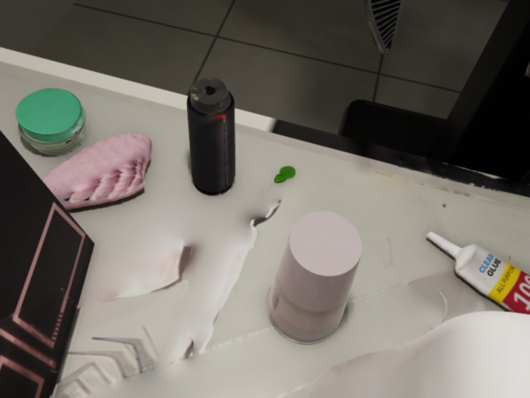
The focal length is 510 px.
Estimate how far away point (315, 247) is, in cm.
37.0
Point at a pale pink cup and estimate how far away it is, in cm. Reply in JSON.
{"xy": [298, 308], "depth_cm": 40.5}
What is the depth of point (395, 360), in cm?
24.5
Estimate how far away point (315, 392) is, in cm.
34.8
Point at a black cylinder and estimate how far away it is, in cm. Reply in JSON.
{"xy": [205, 150], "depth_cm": 46.9}
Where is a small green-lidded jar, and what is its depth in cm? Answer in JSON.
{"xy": [70, 144], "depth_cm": 53.6}
